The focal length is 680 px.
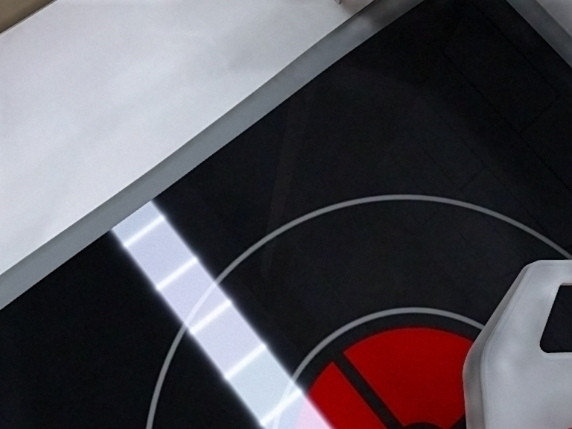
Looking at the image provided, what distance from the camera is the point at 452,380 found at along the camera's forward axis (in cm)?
13.6

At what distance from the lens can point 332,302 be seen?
0.454 feet

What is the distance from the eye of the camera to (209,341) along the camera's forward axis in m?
0.135

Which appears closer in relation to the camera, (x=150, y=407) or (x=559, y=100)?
(x=150, y=407)

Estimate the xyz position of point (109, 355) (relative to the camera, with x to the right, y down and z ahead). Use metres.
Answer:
(-0.034, 0.028, 0.133)

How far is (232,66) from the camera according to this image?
155 mm

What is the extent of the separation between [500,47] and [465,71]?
11mm

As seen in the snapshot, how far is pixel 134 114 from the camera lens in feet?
0.494

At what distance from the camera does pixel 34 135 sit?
14.8cm

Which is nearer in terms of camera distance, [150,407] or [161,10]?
[150,407]

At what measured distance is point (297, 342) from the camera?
0.136m

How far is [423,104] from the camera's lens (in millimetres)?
151

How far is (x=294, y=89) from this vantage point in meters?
0.150

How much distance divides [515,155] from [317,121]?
0.144 feet

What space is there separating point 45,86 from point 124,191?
3.2 centimetres

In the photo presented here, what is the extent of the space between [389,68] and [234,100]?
3.5 centimetres

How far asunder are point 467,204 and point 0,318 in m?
0.098

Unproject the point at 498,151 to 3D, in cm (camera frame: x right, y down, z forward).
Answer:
(4.7, -1.4, 14.9)

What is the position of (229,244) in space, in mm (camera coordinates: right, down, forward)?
(-12, 6, 140)
